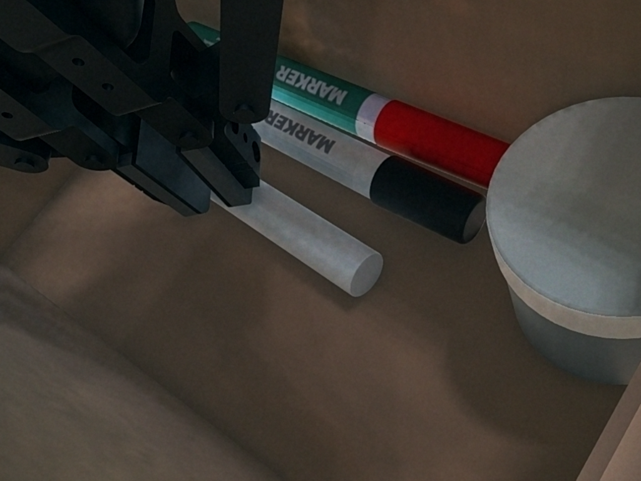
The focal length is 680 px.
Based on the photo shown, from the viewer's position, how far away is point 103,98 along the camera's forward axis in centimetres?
15.0

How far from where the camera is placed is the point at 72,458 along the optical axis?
10.5 cm

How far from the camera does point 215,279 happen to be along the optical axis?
22.3cm

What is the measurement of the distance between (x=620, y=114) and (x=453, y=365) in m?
0.08

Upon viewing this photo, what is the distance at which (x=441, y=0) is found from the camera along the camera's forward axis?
0.551 ft

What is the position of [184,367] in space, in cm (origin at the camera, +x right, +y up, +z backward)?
(-4.2, -4.0, -21.2)

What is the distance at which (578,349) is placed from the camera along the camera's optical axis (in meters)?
0.15

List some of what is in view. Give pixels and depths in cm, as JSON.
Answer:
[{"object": "green marker", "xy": [334, 107], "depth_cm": 22.1}, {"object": "white marker", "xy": [284, 227], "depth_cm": 20.5}]

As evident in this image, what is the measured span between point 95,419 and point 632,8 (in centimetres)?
13.2

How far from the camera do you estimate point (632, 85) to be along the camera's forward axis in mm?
153

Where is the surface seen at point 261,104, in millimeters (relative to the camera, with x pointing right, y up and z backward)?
(-14, 32, -161)

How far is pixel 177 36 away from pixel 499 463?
0.13 m

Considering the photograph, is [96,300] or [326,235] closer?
[326,235]

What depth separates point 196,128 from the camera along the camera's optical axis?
0.17m

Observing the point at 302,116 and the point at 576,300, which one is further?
the point at 302,116

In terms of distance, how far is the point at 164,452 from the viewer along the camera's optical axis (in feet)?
0.46

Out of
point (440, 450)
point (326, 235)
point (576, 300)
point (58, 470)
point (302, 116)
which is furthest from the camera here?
point (302, 116)

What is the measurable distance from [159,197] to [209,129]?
42mm
